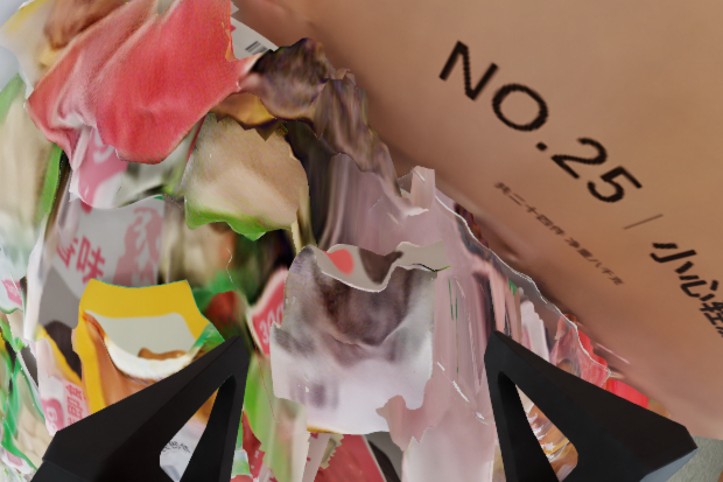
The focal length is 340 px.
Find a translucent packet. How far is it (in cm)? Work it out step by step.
Pixel: (325, 365)
Opposite edges: (269, 336), (432, 336)
Size in pixels = 432 - 269 = 163 px
Real size: about 7.6 cm
Depth = focal length * real size / size in pixels = 340 * 7.6 / 163 = 15.9 cm
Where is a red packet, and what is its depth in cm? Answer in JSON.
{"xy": [151, 92], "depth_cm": 10.7}
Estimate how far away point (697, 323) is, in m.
0.132
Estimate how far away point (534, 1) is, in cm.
7.2
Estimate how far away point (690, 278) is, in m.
0.113
